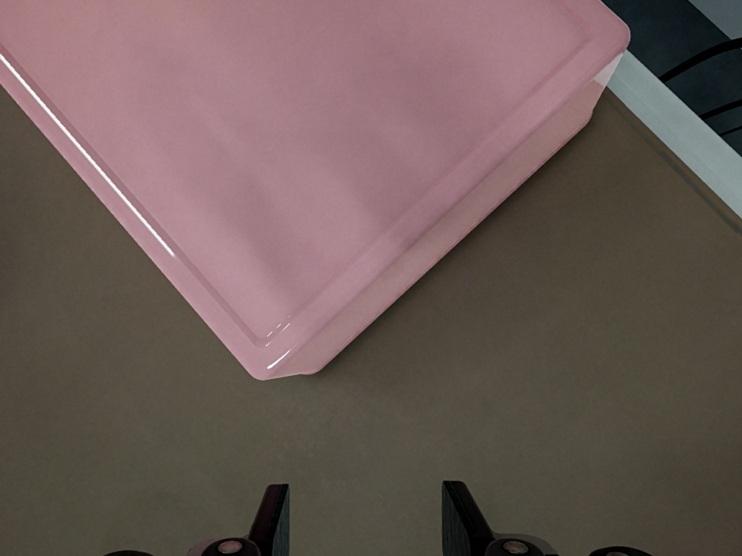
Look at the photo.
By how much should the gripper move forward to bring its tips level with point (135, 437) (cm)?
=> 20.1 cm
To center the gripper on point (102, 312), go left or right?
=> Left
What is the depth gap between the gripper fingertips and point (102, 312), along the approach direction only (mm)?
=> 207 mm
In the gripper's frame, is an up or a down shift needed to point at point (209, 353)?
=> Up
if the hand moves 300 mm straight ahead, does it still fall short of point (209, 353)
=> No
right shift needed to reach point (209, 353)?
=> No
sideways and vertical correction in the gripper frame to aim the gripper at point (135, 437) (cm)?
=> 14.1 cm left / 3.6 cm down
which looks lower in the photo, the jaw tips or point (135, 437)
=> The jaw tips
